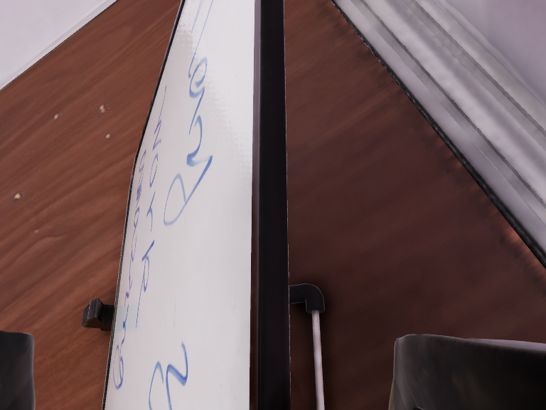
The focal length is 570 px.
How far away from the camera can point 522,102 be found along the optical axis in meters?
0.393

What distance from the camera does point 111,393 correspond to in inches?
12.86

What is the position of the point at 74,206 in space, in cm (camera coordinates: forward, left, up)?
(48.1, 16.9, -0.1)

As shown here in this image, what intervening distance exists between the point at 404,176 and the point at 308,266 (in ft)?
0.269

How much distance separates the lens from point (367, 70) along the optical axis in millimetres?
408

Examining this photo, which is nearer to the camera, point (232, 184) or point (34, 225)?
point (232, 184)

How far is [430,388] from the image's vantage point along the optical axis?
74 mm

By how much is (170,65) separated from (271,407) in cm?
24.2

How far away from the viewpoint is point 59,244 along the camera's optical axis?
0.469 metres

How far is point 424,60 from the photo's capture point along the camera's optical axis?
17.35 inches

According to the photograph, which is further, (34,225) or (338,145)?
(34,225)

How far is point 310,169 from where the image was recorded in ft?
1.291

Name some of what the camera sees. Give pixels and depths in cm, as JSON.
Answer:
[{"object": "whiteboard stand", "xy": [305, 291], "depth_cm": 34.3}]

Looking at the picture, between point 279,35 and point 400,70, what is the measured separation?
1.106ft

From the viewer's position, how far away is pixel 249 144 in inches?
4.99

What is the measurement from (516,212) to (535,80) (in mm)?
85

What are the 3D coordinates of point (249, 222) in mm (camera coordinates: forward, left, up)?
(118, 5, -4)

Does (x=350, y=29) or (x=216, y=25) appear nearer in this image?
(x=216, y=25)
